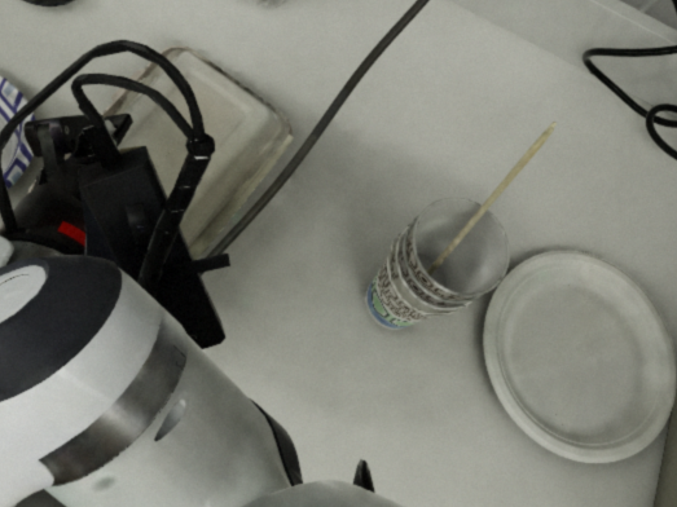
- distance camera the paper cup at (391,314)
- about 79.3 cm
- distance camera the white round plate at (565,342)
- about 89.0 cm
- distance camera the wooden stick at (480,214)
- about 69.8 cm
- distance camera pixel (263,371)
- about 79.6 cm
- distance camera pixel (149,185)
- about 43.9 cm
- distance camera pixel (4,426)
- about 33.4 cm
